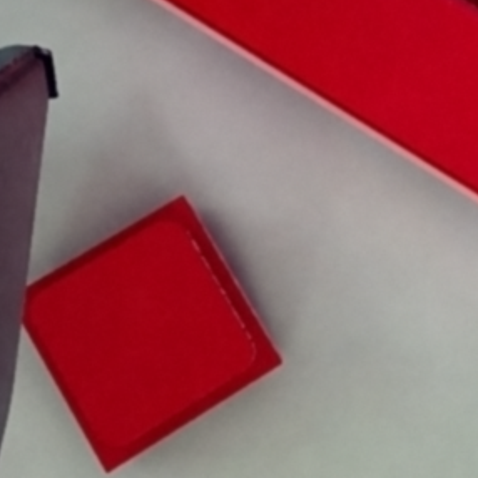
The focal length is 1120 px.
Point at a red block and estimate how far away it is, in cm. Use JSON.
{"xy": [181, 338], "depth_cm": 16.8}
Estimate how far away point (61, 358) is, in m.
0.166
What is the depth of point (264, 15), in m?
0.168
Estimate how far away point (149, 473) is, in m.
0.187
